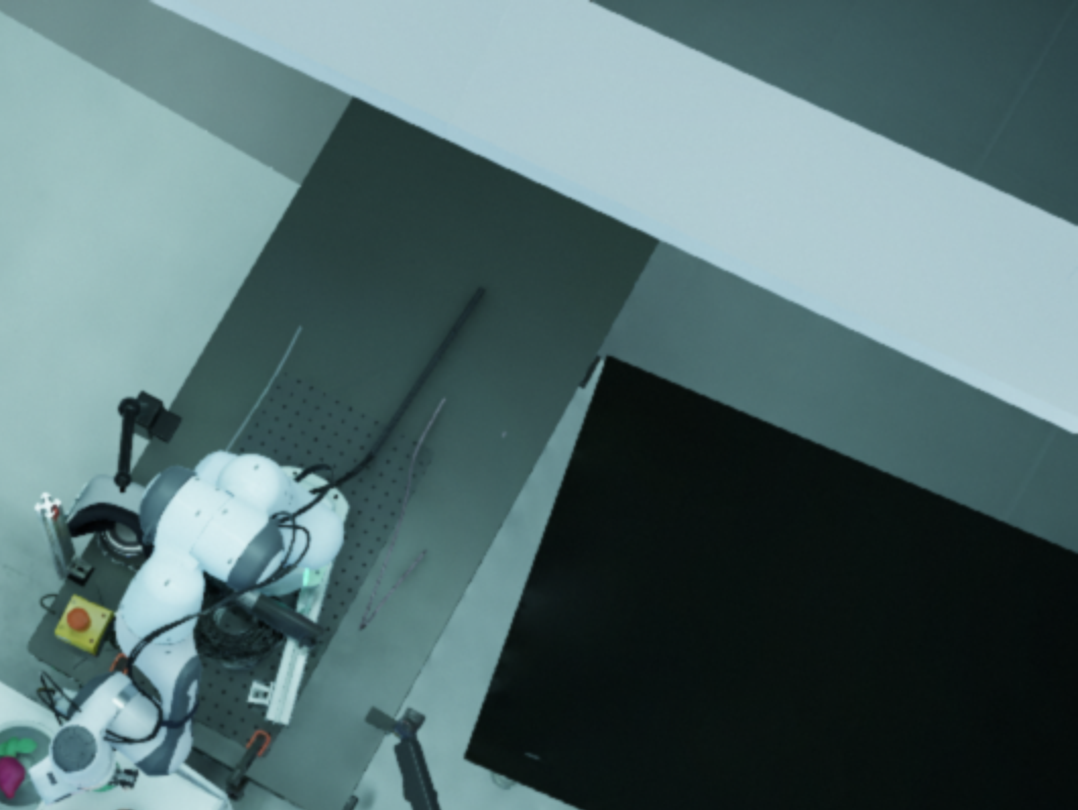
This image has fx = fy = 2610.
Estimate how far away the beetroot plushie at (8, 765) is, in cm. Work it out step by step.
True span ~ 9.4 cm
Edge pixels: (0, 787), (18, 739)
Span in the image = sqrt((18 - 0)**2 + (787 - 739)**2) = 51 px
Depth = focal length * true span / span in the image = 2610 * 9.4 / 51 = 481.1 cm
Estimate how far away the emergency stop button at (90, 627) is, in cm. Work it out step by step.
True span ~ 9.2 cm
Edge pixels: (61, 613), (109, 637)
Span in the image = sqrt((109 - 61)**2 + (637 - 613)**2) = 54 px
Depth = focal length * true span / span in the image = 2610 * 9.2 / 54 = 444.7 cm
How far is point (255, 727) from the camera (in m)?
4.360
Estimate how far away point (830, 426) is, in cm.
525.8
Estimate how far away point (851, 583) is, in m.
4.463
